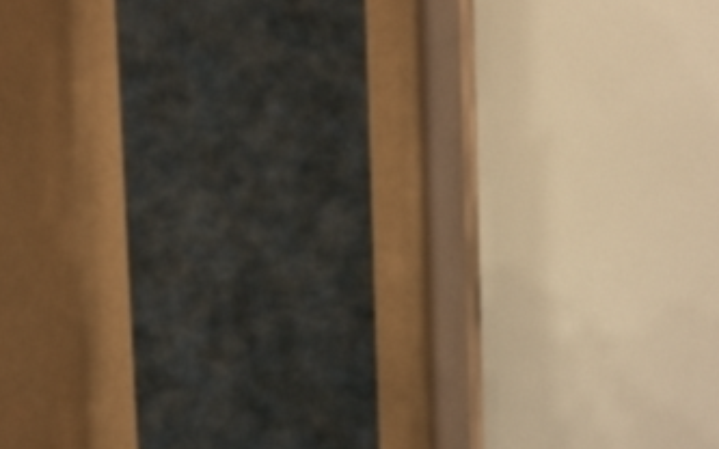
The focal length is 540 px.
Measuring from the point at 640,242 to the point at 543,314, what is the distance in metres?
0.035

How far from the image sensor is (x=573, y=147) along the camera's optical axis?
0.160 meters

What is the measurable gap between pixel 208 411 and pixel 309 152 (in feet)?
0.289

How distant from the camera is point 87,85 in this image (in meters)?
0.173

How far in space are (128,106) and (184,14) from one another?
0.112 ft

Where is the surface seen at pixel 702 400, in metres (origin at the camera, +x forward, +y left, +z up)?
(0.159, -0.102, -0.052)

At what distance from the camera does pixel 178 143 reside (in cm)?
16.9

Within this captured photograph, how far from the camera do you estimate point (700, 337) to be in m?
0.158

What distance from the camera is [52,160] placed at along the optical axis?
0.167 metres

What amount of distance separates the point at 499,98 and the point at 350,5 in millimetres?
52

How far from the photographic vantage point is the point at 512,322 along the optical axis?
166 millimetres

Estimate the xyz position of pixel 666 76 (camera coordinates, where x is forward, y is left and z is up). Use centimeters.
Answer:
(15.5, -8.9, 4.3)

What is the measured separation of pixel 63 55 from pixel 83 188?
1.66 inches

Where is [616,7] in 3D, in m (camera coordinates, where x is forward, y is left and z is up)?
(0.155, -0.075, 0.063)

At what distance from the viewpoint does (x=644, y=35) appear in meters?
0.155

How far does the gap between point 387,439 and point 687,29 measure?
0.487 feet

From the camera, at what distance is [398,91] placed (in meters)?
0.156

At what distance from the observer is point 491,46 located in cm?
16.1
